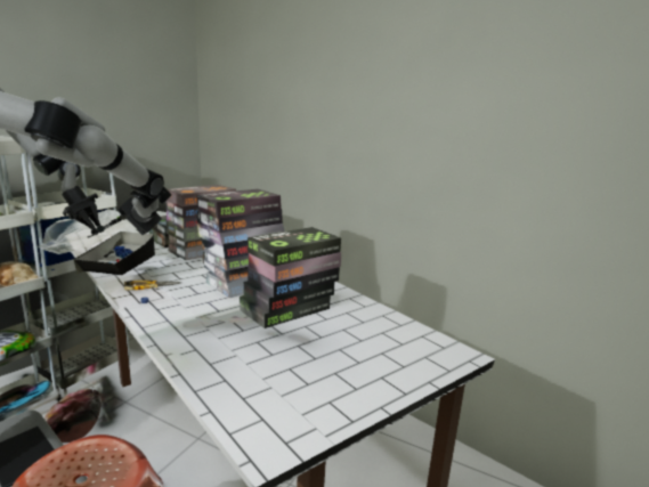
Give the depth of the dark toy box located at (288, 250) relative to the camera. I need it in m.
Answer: 1.08 meters
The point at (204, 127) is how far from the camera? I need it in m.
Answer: 2.38 meters
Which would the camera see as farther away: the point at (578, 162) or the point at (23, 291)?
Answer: the point at (23, 291)
